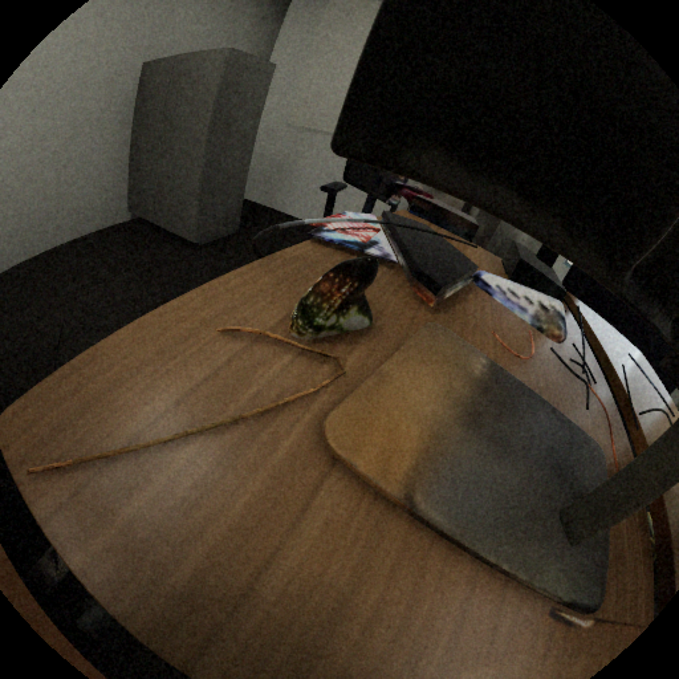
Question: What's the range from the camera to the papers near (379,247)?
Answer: Approximately 17.7 inches

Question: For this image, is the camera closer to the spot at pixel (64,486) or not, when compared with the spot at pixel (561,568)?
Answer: Yep

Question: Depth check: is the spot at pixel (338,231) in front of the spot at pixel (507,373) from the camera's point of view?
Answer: Nope

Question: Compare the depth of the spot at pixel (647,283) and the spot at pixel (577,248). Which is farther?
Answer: The spot at pixel (647,283)

